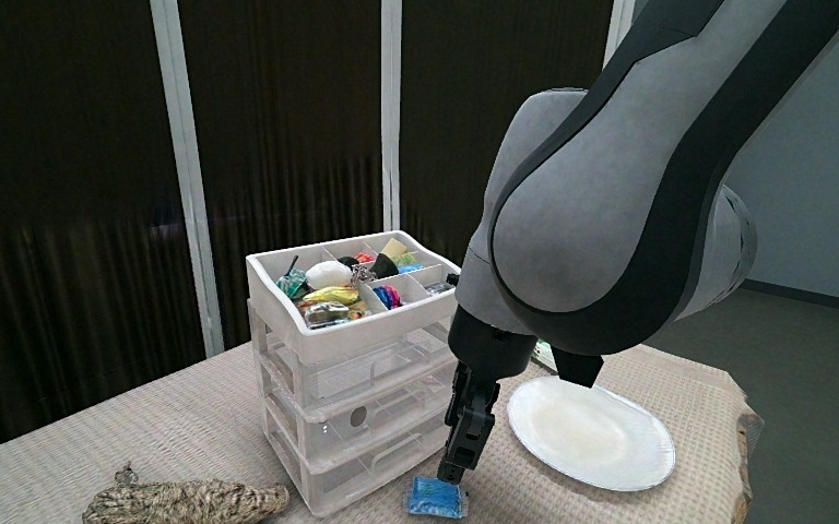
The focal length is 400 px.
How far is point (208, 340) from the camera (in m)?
1.156
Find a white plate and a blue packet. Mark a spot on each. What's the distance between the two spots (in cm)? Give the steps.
White plate: pixel (609, 426), depth ≈ 54.8 cm
Blue packet: pixel (433, 500), depth ≈ 41.8 cm
Gap across the image ≈ 24.7 cm
Depth gap = 54.8 - 41.8 = 13.0 cm
Straight-line distance = √(gap across the image² + depth gap²) = √(24.7² + 13.0²) = 27.9 cm
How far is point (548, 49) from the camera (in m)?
1.061
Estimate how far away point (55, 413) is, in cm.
85.8
